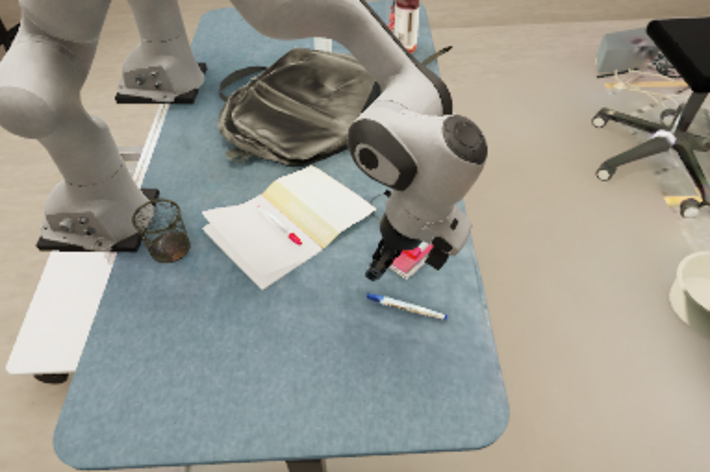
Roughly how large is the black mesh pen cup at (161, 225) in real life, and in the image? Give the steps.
Physical size ≈ 12.6 cm
Opposite edges: (149, 201), (178, 260)
Size in pixels = √((178 - 149)² + (260 - 201)²) = 66 px
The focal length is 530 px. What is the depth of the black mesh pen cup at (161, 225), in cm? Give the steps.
Distance from the camera = focal length · physical size / size in pixels = 530 · 12.6 / 66 = 101.2 cm
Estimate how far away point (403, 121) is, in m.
0.67
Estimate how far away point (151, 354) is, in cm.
91.4
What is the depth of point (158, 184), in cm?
118.6
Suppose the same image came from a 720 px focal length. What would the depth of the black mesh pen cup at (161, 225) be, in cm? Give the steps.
Distance from the camera = focal length · physical size / size in pixels = 720 · 12.6 / 66 = 137.5 cm
